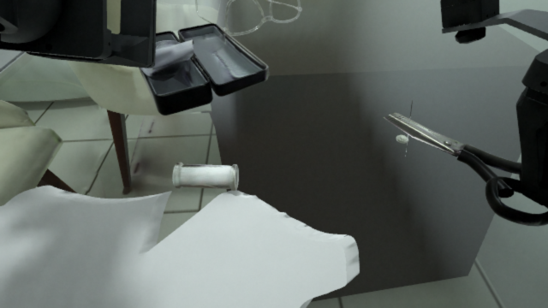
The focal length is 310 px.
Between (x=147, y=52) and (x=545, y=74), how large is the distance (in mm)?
224

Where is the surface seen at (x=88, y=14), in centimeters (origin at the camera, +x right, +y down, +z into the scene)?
(-11.1, -8.4, 18.7)

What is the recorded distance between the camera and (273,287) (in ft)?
0.611

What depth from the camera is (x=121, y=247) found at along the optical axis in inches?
8.23

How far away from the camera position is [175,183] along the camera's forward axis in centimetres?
24.8

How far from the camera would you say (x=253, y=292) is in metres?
0.185

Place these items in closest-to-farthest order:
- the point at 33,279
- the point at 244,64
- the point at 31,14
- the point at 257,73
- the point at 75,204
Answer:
1. the point at 31,14
2. the point at 33,279
3. the point at 75,204
4. the point at 257,73
5. the point at 244,64

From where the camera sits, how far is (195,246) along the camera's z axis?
209 mm

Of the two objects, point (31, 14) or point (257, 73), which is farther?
point (257, 73)

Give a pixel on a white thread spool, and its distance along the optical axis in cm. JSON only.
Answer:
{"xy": [180, 180], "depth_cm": 24.8}

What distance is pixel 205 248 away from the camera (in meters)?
0.208

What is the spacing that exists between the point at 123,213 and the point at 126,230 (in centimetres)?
1.7

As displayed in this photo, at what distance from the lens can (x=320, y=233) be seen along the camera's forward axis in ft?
0.732

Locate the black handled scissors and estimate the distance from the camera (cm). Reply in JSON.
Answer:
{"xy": [450, 147], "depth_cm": 25.1}

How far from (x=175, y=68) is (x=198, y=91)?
6.1 centimetres

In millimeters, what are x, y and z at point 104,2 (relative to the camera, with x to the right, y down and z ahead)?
(-102, -92, 189)

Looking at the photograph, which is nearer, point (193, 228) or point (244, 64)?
point (193, 228)

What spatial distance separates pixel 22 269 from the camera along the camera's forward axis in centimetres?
19.8

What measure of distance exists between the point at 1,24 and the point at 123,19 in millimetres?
80
